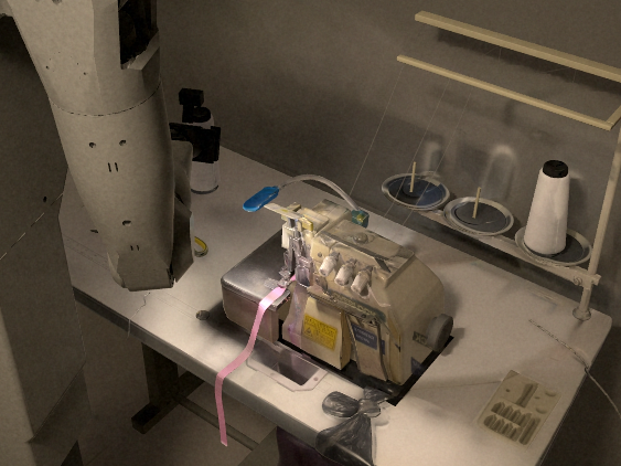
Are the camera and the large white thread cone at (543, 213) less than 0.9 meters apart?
no
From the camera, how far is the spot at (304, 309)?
1.37 meters
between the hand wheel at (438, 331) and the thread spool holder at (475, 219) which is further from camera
the thread spool holder
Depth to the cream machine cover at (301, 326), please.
1.38 meters
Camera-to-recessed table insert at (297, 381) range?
1.43 meters
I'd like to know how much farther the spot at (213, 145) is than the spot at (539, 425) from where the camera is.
0.25 meters
